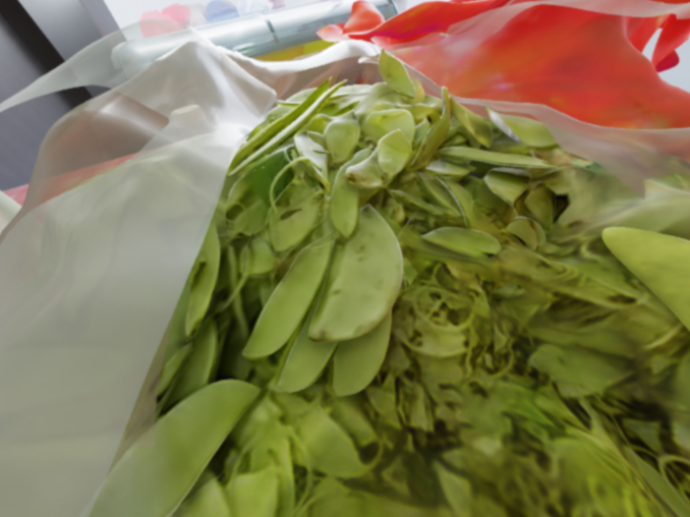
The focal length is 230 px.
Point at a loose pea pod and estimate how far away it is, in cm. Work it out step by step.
Position in the image: (270, 323)
Opposite edges: (259, 356), (329, 233)
Size in the image = sqrt((329 - 259)**2 + (356 - 233)**2) = 142 px
Actual size ~ 6.2 cm
Distance from the camera = focal length * actual size / size in the image = 230 * 6.2 / 142 = 10.0 cm
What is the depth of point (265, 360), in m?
0.112
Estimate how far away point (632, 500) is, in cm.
7.0
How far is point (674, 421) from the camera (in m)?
0.091
